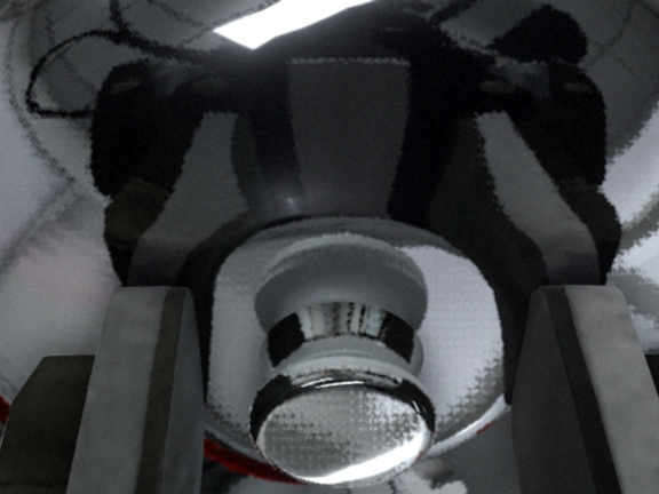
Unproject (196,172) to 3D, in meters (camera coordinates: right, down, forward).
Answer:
(-0.011, -0.006, 0.084)

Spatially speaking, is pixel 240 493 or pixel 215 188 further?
pixel 240 493

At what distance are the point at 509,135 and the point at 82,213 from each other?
0.04 meters

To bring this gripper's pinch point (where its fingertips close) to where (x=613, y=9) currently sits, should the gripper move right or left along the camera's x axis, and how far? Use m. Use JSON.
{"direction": "right", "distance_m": 0.018}

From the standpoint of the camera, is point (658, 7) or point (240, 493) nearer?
point (658, 7)

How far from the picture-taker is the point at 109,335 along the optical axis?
83mm

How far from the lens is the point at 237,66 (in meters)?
0.08

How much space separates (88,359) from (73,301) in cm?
1.0

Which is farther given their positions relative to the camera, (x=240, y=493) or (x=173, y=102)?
(x=240, y=493)

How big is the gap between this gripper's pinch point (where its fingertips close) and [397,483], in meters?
0.02

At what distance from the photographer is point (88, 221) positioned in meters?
0.09

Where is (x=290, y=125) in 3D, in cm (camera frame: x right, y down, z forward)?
(-0.3, -1.0, 8.1)

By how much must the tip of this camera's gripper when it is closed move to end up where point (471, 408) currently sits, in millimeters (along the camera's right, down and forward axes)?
(11, 6, 5)

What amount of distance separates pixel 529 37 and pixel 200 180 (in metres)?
0.03

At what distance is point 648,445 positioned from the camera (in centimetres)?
7.6

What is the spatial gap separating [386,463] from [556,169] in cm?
3.0

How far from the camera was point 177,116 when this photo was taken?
8.1 centimetres

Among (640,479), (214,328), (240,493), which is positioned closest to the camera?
(640,479)

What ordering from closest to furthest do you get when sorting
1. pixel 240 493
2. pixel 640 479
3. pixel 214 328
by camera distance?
pixel 640 479
pixel 214 328
pixel 240 493

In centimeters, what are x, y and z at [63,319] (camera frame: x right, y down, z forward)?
(-2.5, 0.7, 9.6)

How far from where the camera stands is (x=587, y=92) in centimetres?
8.1

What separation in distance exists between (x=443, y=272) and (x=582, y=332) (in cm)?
1.3

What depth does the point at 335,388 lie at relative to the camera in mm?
86

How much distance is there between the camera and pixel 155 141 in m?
0.08

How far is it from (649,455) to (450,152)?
27 mm

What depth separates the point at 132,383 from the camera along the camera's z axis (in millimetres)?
79

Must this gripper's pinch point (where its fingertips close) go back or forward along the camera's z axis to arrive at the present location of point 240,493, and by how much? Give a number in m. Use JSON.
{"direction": "forward", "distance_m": 0.019}
